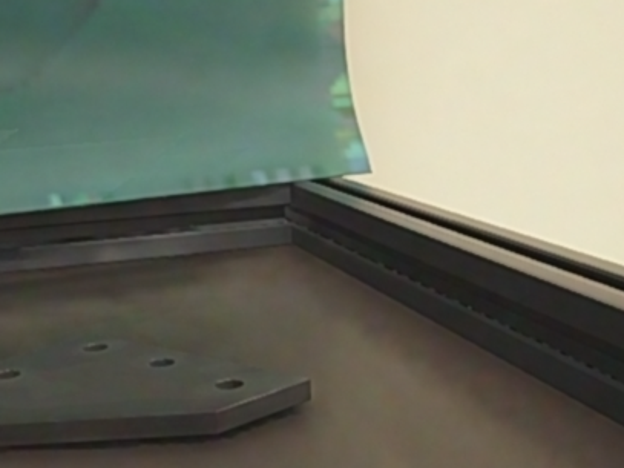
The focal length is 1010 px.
With point [181, 445] as zero, what's the depth of point [532, 255] (cm)? Just the number. Answer: 5.3
what depth is the gusset seen at [62, 408] at
Measure in cm. Just the number. Answer: 16.9
Find the depth of point [78, 295]. Measure in cm. Just the number. Answer: 26.7
which is nearer, point [198, 168] or point [166, 312] Answer: point [166, 312]
How far from the camera would you say point [69, 286] is (cm)? Just the number. Answer: 27.8
Guess how far point [325, 31] is from the lens. Measure in cm. Just the number. Answer: 33.6
